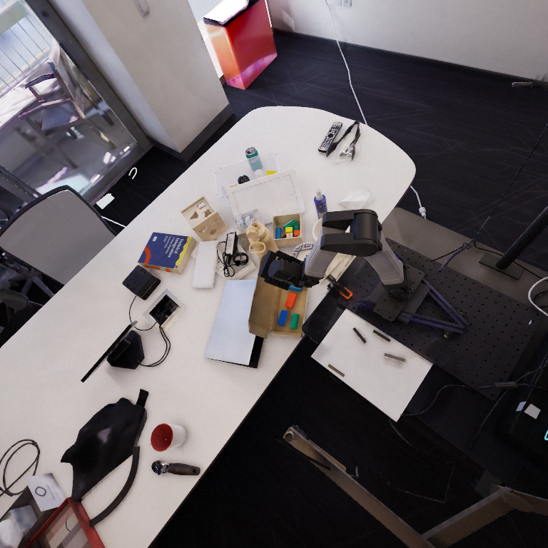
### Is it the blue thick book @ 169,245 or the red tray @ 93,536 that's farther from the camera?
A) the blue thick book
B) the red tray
A

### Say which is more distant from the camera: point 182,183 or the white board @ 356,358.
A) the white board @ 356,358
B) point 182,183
B

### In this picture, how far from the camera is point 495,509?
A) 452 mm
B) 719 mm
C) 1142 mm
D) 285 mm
A

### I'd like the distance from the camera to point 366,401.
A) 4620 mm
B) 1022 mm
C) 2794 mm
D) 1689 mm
D

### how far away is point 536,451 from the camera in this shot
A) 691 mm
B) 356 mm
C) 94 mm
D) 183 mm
A

